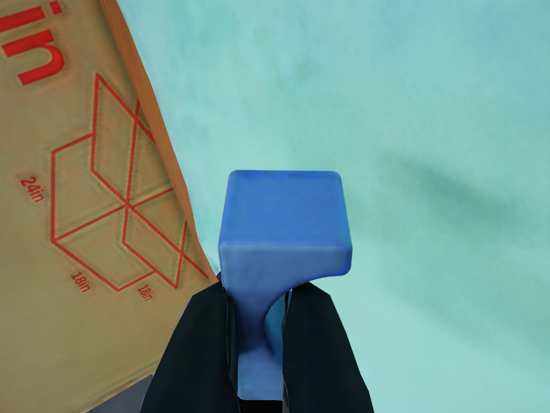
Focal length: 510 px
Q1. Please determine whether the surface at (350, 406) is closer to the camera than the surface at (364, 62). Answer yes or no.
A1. Yes.

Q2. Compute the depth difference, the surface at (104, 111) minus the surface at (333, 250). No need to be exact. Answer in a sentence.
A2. The additional distance from the camera to the surface at (104, 111), beyond the surface at (333, 250), is 15 centimeters.

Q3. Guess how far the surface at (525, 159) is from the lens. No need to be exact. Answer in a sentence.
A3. Looking through the camera, the surface at (525, 159) is about 11 centimeters away.

